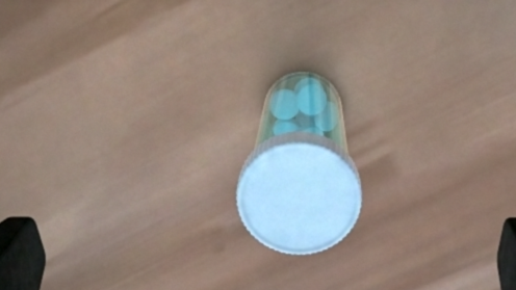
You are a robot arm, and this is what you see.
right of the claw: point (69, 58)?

no

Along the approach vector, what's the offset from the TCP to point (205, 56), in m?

0.087 m forward.

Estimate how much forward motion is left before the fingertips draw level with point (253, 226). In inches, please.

That'd be 0.8 in.

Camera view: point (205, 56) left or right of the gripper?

Point (205, 56)? left.

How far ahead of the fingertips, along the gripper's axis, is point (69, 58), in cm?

8.6 cm more.

